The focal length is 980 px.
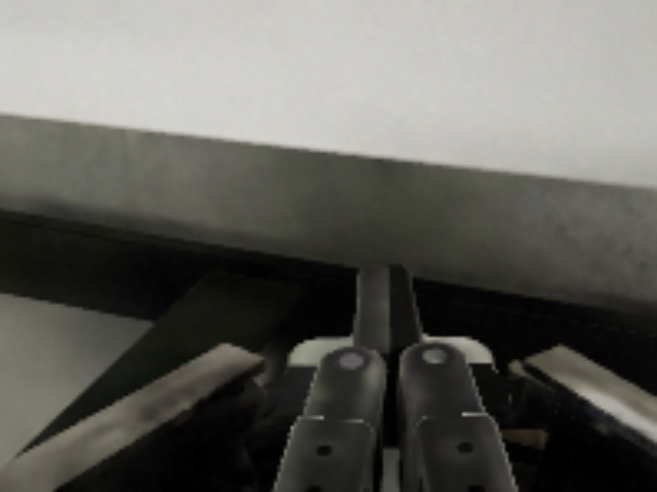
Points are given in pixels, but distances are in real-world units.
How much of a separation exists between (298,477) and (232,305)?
1.822 ft

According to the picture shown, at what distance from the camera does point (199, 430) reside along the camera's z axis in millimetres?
155

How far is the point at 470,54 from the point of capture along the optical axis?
0.635 ft

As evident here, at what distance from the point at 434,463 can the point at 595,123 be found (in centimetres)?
8.5

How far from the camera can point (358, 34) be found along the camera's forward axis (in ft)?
0.66

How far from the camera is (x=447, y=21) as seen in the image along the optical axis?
19.3cm

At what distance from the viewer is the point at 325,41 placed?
0.20m

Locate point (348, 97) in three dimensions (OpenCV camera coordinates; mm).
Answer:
(4, -31, 206)

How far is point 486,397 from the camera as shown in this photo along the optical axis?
0.549 feet

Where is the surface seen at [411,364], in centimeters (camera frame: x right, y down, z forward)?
(1.4, 2.0, 16.6)

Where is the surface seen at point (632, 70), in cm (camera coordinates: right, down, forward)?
(5.8, -3.3, 18.4)

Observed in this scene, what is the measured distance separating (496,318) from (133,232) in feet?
0.96

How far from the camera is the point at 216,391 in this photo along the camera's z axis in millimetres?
158

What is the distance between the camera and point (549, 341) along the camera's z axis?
0.67 m

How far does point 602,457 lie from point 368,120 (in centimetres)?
8.4

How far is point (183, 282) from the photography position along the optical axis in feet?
2.47
